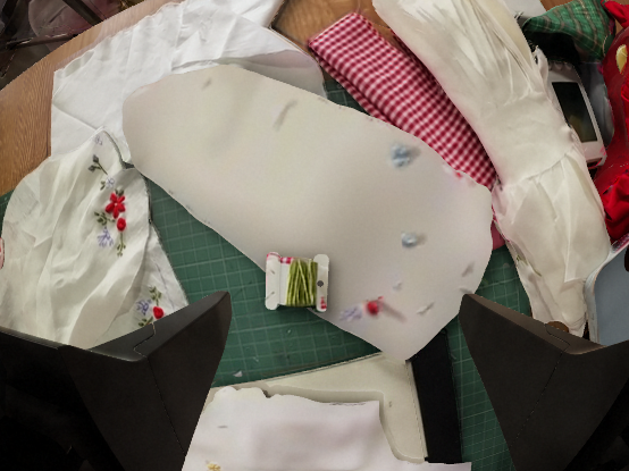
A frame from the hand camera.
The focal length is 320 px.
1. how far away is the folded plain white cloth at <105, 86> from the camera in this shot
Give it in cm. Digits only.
22.1
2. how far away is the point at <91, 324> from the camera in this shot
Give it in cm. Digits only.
20.7
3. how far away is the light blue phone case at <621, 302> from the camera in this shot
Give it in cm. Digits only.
16.3
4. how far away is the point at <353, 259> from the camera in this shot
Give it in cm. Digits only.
20.0
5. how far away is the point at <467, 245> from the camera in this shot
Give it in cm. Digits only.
19.2
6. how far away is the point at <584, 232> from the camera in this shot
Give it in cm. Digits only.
14.8
